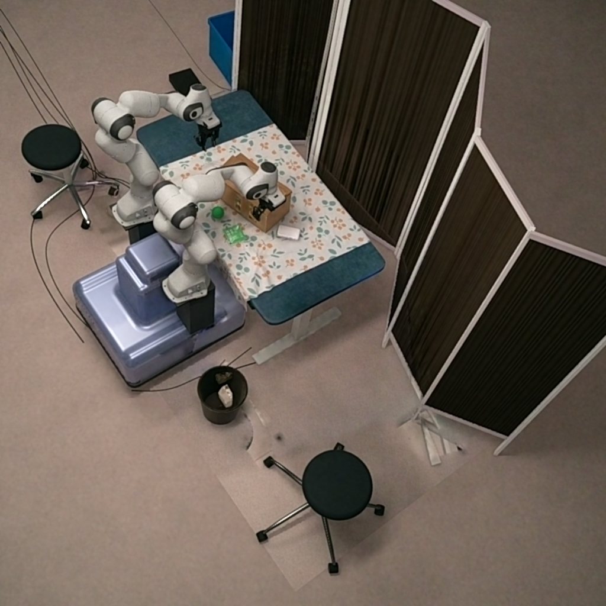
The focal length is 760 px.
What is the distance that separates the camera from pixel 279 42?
4.34 m

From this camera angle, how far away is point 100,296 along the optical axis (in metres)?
3.92

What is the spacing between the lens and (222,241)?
372.1cm

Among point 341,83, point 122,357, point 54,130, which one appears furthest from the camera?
point 54,130

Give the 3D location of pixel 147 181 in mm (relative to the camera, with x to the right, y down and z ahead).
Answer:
(-702, -548, 3421)

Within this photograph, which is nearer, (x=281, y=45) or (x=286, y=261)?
(x=286, y=261)

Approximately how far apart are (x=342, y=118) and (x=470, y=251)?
4.562ft

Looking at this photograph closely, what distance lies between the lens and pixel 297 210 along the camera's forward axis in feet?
12.70

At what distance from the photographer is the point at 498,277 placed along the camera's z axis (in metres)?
2.98

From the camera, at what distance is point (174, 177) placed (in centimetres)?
388.7

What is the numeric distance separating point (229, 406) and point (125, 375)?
0.59 meters

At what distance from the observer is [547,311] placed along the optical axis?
301.2 centimetres

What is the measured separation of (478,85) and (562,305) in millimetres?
976

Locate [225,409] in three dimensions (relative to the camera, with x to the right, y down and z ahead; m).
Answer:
(-0.417, 0.570, 4.074)

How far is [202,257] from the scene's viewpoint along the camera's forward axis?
3.22 m

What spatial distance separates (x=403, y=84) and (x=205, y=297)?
4.732ft

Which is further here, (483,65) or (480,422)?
(480,422)
